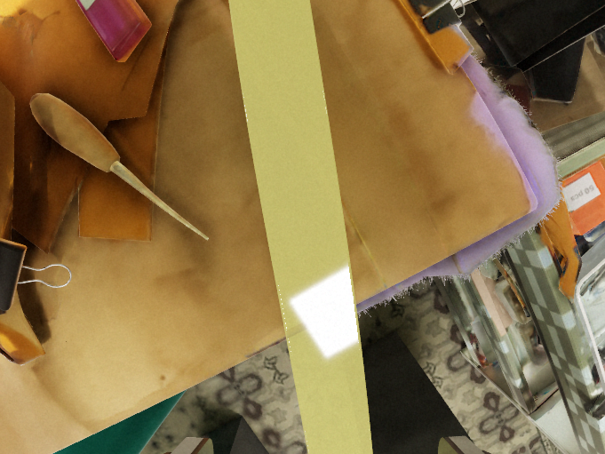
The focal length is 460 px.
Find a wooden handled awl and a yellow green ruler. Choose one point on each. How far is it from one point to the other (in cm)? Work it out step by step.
Wooden handled awl: pixel (52, 113), depth ~ 18.2 cm
Yellow green ruler: pixel (317, 356), depth ~ 22.3 cm
Gap in the image plane ~ 17.3 cm
Depth gap = 22.3 - 18.2 = 4.1 cm
Distance = sqrt(gap in the image plane**2 + depth gap**2) = sqrt(17.3**2 + 4.1**2) = 17.8 cm
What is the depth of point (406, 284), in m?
0.227
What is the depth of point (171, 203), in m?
0.209
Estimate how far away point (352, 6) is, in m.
0.193
